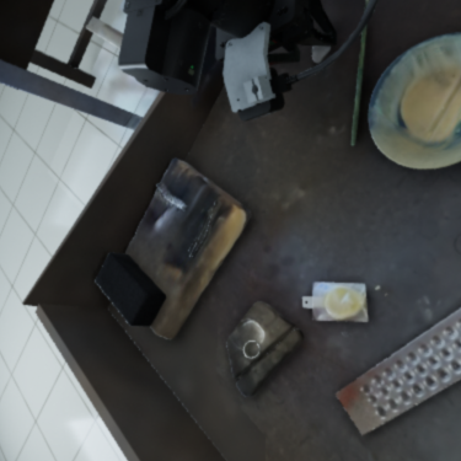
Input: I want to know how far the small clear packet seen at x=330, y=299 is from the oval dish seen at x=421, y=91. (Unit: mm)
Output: 215 millimetres or so.
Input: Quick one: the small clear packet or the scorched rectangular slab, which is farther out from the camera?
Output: The scorched rectangular slab, by depth.
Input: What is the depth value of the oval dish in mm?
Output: Depth: 496 millimetres.
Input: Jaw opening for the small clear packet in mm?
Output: 38 millimetres, roughly.
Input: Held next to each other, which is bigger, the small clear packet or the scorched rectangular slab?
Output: The scorched rectangular slab is the larger one.
